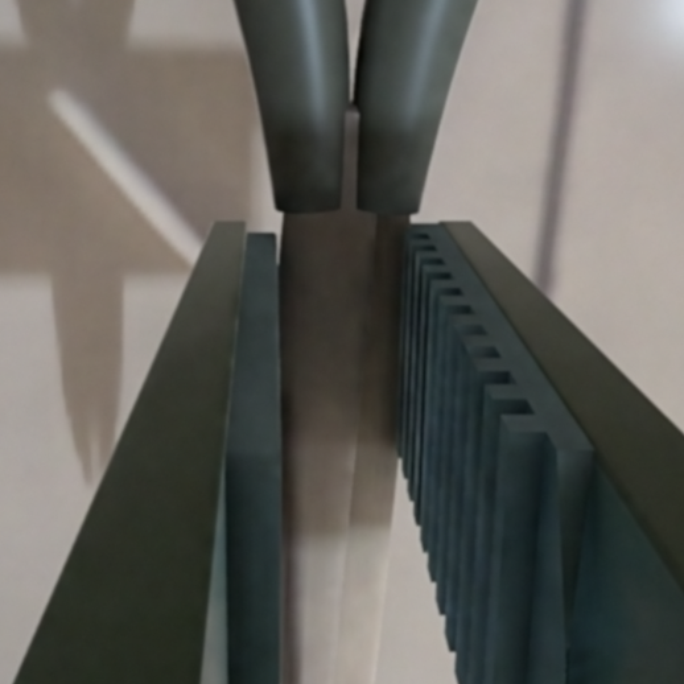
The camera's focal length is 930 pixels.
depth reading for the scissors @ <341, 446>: 9.9cm
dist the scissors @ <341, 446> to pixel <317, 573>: 1.5cm
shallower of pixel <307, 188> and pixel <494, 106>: Pixel <307, 188>
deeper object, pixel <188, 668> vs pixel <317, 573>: Pixel <317, 573>
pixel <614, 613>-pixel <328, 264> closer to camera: Pixel <614, 613>
